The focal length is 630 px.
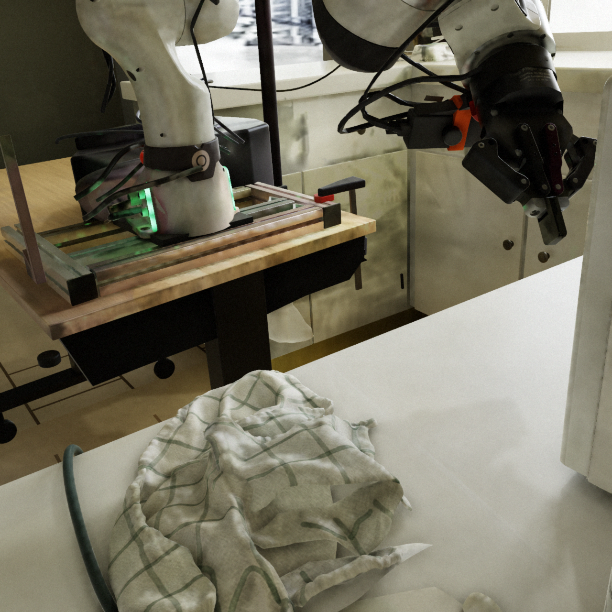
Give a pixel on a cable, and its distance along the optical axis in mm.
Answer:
(82, 536), 458 mm

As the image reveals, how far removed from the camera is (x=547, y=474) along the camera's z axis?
51.6 centimetres

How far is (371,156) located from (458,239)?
0.405m

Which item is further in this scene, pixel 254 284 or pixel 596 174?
pixel 254 284

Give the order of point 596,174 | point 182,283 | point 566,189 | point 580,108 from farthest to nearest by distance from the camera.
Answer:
point 580,108, point 182,283, point 566,189, point 596,174

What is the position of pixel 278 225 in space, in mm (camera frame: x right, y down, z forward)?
(-46, -137, 1081)

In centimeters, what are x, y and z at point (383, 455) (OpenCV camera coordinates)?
(6.7, 13.1, 55.2)

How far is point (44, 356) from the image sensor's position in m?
0.861

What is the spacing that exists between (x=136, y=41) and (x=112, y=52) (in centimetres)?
4.4

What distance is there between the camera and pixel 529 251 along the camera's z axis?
1.874m

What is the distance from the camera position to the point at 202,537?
412 millimetres

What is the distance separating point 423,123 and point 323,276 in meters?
0.543

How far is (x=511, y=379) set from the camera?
65.2cm

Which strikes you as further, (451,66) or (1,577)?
(451,66)

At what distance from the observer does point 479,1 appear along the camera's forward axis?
52.7 centimetres

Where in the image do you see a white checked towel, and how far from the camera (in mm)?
[276,518], 435 mm

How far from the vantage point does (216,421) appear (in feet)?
1.702

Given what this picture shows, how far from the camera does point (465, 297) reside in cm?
215.0

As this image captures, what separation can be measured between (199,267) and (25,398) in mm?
1112
